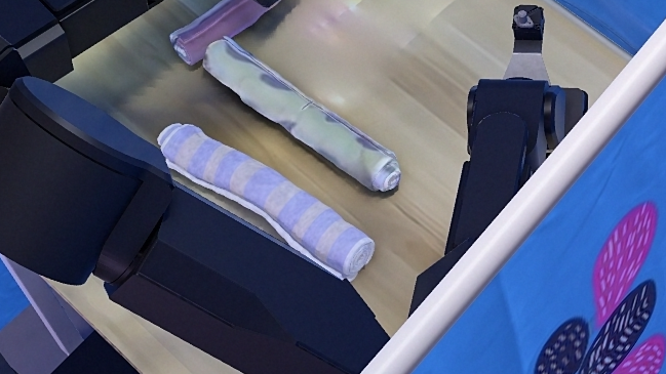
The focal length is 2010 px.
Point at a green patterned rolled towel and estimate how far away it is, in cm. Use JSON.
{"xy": [356, 150], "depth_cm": 207.0}
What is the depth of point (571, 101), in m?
1.81
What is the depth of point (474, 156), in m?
1.66
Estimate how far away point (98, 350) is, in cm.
261.7
